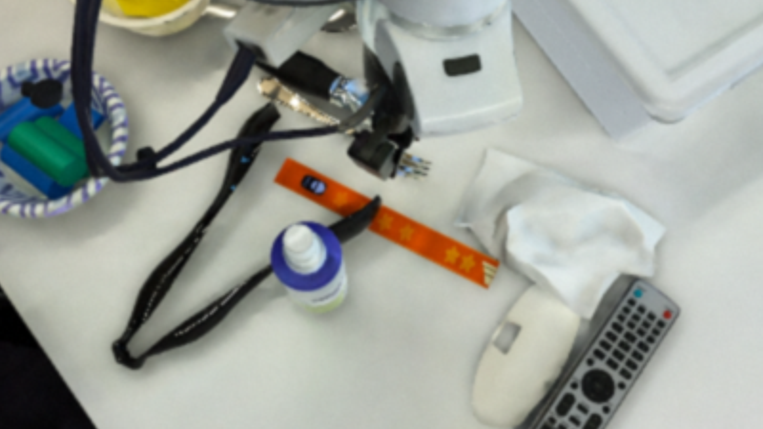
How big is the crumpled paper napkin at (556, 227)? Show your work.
Real span ≈ 16.5 cm
Endpoints: (479, 175), (626, 274)
Apparent span = √((626 - 479)² + (274 - 175)²) = 177 px
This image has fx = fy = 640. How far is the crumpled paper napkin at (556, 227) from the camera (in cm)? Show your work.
Depth = focal length × real span / apparent span = 640 × 16.5 / 177 = 59.7 cm
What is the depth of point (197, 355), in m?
0.57
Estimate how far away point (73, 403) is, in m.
1.26
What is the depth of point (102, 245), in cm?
58.6
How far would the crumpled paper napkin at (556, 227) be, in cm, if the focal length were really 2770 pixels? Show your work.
Depth = focal length × real span / apparent span = 2770 × 16.5 / 177 = 258.2 cm
